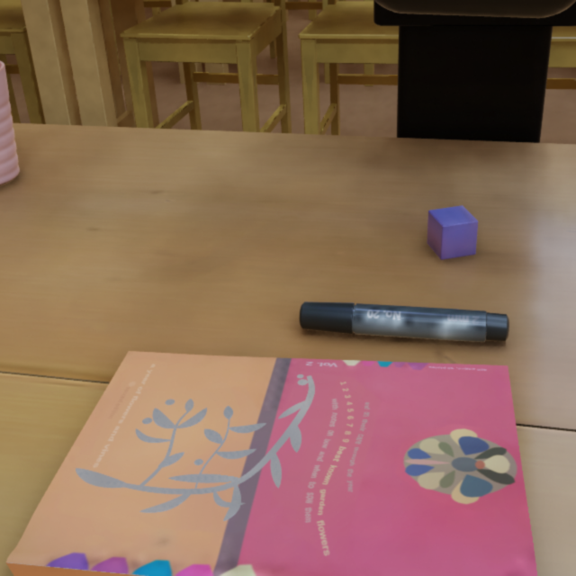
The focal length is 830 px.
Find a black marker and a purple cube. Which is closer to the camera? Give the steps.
Black marker: at (415, 328), depth ≈ 51.7 cm
Purple cube: at (445, 232), depth ≈ 60.5 cm
Comparison: 51.7 < 60.5
Closer to the camera: black marker
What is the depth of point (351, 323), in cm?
52.4
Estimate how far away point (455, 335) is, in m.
0.52
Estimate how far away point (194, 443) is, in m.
0.42
